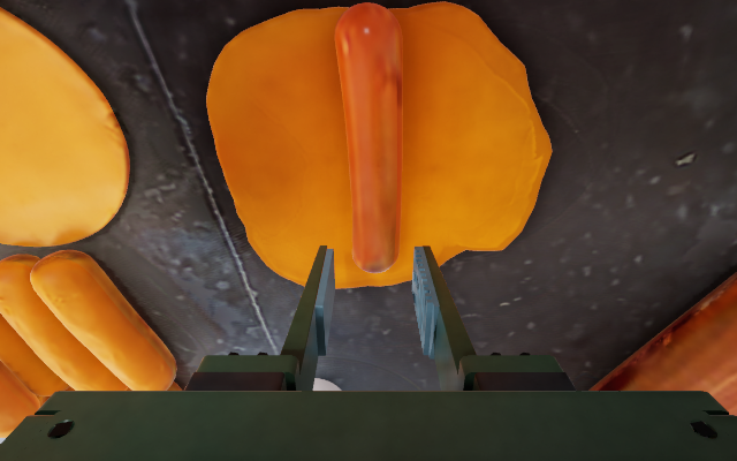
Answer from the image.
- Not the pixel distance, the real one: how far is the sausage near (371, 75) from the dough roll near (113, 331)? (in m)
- approximately 0.222 metres
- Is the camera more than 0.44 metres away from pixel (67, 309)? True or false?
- false
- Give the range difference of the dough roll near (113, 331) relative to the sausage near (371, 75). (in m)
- approximately 0.102 metres
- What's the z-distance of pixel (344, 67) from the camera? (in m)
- approximately 0.142 metres
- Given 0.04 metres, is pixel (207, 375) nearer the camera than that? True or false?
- false
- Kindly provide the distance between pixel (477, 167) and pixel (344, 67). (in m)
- approximately 0.078 metres
